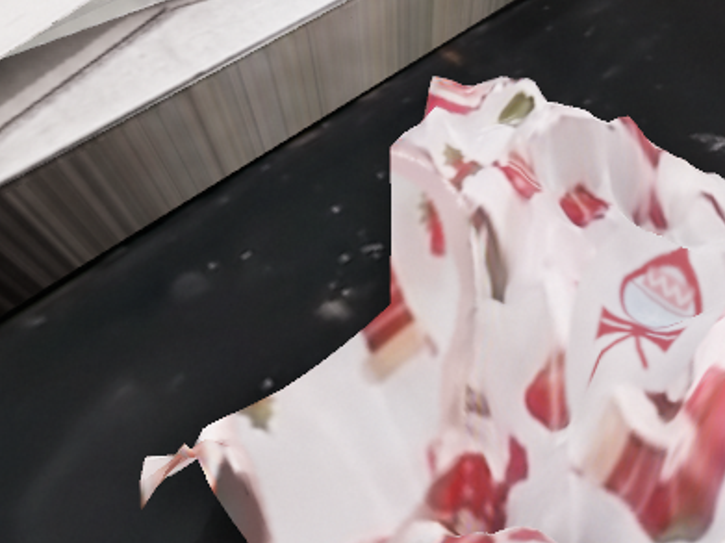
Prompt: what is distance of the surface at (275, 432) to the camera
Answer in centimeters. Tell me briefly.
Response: Roughly 10 cm from the viewpoint.

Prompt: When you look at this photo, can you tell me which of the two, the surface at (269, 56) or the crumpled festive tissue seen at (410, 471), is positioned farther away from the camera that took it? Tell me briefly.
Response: The surface at (269, 56) is the farther one.

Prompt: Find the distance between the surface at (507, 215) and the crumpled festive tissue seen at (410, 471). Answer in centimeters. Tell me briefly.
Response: About 6 cm apart.

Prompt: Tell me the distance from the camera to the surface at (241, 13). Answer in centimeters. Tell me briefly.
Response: Roughly 15 cm from the viewpoint.

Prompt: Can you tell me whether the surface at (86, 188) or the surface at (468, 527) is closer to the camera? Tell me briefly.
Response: The surface at (468, 527).

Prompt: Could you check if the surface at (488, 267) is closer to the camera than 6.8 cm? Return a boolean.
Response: False

